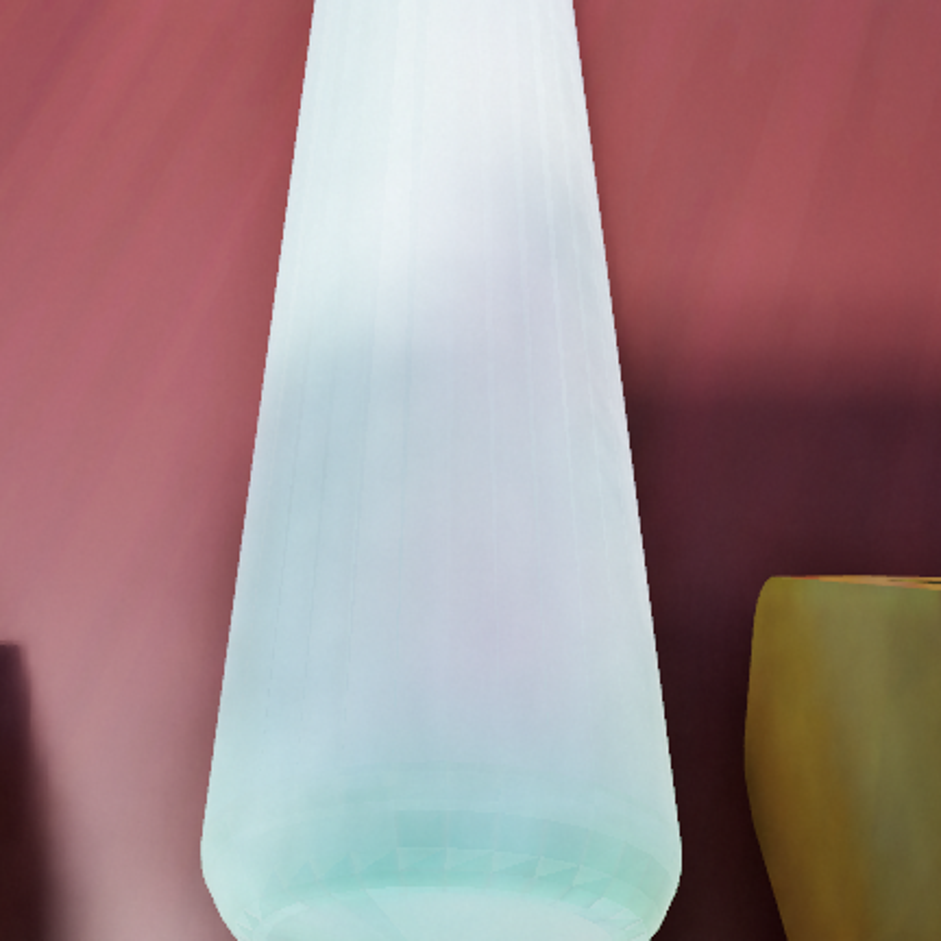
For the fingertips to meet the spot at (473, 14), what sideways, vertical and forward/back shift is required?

right: 0.7 centimetres; up: 3.7 centimetres; forward: 1.4 centimetres

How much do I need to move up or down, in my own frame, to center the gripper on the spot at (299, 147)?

up: 3.0 centimetres

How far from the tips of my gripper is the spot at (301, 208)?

2.8 centimetres

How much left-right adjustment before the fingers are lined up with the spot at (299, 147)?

left: 0.3 centimetres

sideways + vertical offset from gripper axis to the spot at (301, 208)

left: 0.3 centimetres; up: 2.7 centimetres

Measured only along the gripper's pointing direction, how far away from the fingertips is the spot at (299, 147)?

1.4 centimetres

